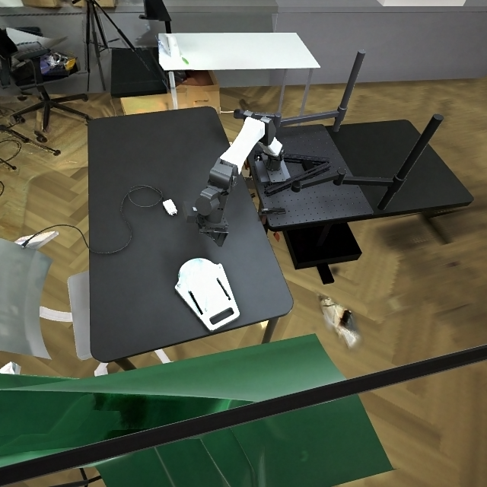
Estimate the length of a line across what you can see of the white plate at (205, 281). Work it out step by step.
Real size ≈ 16.3 cm
Edge pixels: (187, 303), (227, 281)
Size in the image = √((227 - 187)² + (303 - 281)²) = 46 px
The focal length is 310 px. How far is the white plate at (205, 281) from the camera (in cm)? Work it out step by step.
Distance from the camera = focal length · real size / size in the image = 310 · 16.3 / 46 = 109.8 cm
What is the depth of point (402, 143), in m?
1.65
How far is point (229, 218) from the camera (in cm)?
130.3
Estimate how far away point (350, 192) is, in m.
1.41
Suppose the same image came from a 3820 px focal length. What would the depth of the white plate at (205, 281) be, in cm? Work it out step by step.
Distance from the camera = focal length · real size / size in the image = 3820 · 16.3 / 46 = 1353.6 cm
